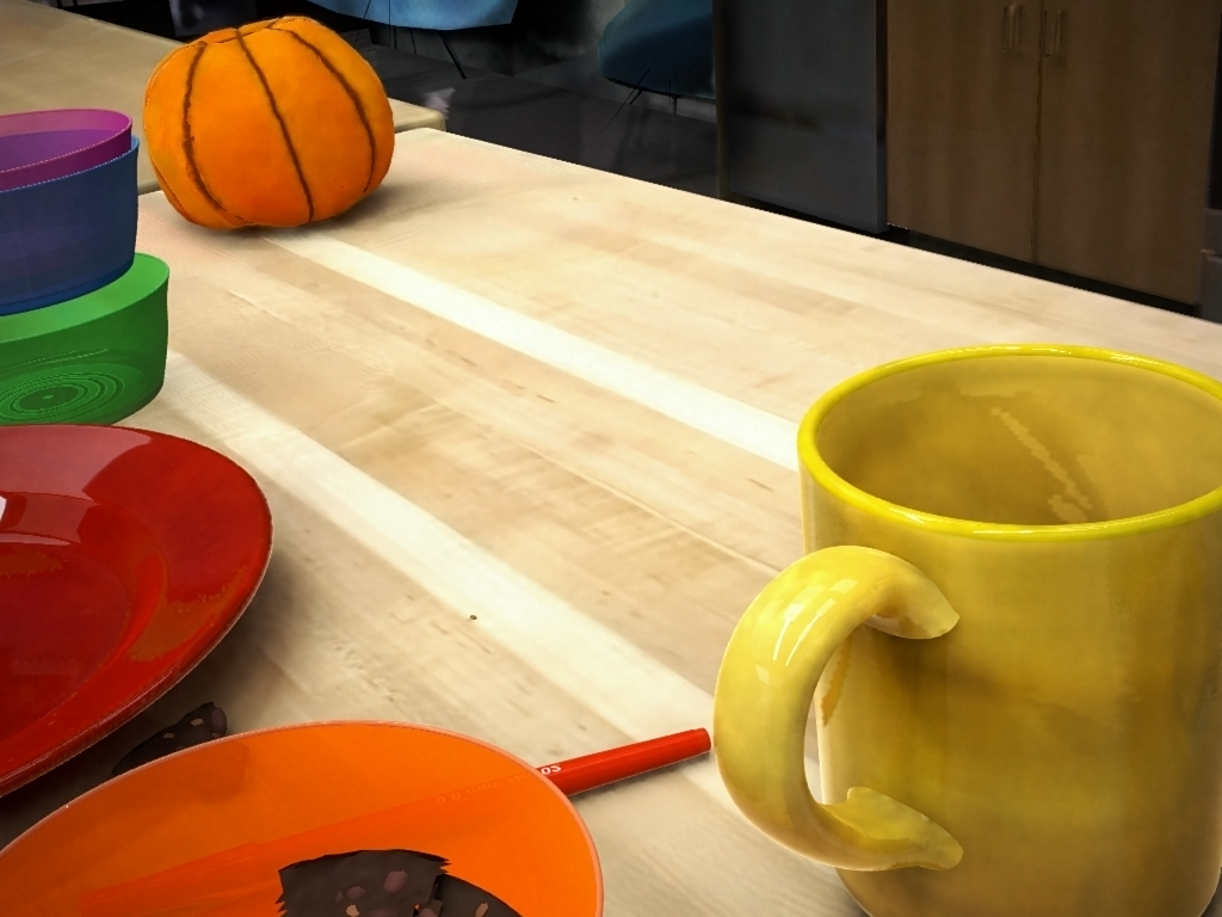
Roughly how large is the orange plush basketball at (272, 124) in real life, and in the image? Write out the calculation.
True span: about 13.8 cm
Edges: (145, 153), (389, 98)
Apparent span = sqrt((389 - 145)^2 + (153 - 98)^2) = 250 px
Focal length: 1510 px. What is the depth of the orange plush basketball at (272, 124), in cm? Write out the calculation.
Depth = focal length * true span / apparent span = 1510 * 13.8 / 250 = 83.4 cm
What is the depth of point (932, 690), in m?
0.270
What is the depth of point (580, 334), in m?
0.653
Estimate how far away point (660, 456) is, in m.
0.532
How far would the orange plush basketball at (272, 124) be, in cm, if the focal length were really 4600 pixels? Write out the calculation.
Depth = focal length * true span / apparent span = 4600 * 13.8 / 250 = 253.9 cm
